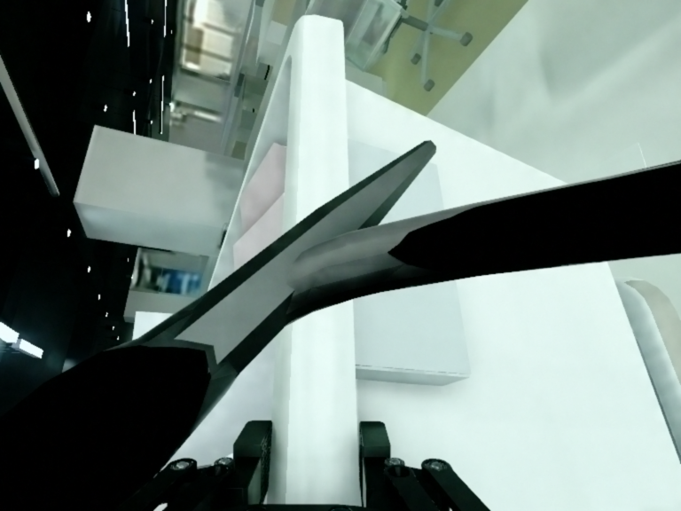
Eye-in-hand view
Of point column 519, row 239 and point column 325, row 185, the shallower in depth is point column 519, row 239.
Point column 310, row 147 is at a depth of 17 cm.
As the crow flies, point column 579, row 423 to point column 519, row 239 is 23 cm.
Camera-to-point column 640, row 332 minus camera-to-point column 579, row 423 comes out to 8 cm.
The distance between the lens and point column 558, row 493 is 17 cm.
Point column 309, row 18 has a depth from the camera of 21 cm.
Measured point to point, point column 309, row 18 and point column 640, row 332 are 29 cm apart.
